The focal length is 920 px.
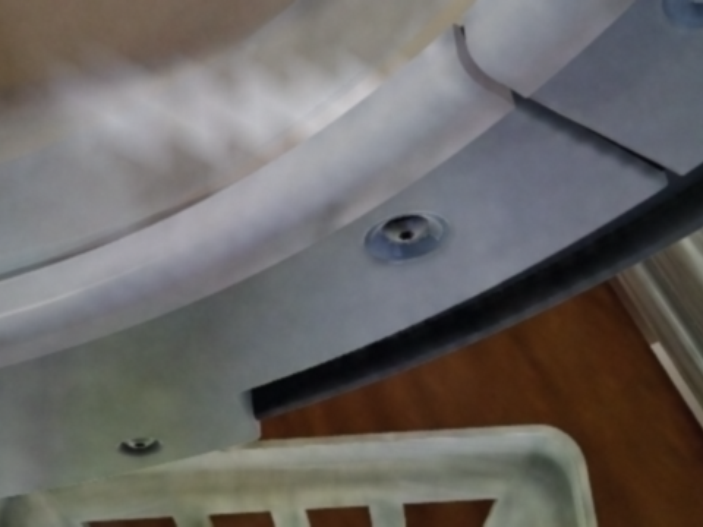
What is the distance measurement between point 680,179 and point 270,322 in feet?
0.137

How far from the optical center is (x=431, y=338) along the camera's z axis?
10.4 centimetres

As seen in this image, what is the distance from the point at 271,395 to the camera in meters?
0.112

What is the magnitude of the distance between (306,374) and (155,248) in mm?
35

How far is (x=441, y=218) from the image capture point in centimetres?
7.9

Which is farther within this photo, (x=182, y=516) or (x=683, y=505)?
(x=683, y=505)

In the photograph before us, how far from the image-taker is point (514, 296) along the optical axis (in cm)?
9.9

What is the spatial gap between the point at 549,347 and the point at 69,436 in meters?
0.140

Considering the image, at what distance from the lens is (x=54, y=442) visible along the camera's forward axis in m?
0.108

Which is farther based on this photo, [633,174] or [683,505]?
[683,505]

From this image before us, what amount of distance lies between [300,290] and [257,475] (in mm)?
77

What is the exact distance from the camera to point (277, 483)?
154 millimetres

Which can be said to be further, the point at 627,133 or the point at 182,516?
the point at 182,516

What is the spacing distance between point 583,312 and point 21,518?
5.33 inches

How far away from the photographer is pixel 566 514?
0.146 metres

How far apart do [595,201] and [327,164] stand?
0.024 meters

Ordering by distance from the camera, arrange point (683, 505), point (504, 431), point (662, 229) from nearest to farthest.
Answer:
point (662, 229) < point (504, 431) < point (683, 505)

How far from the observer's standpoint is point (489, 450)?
149mm

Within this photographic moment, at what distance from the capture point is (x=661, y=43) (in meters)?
0.064

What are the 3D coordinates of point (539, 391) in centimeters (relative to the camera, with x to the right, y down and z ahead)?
(4.4, 3.0, 21.6)

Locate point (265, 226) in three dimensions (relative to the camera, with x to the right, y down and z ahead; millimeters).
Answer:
(-7, -3, 77)

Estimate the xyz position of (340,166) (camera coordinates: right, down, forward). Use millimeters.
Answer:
(-1, -8, 73)

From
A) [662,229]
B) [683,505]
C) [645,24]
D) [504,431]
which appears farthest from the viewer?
[683,505]
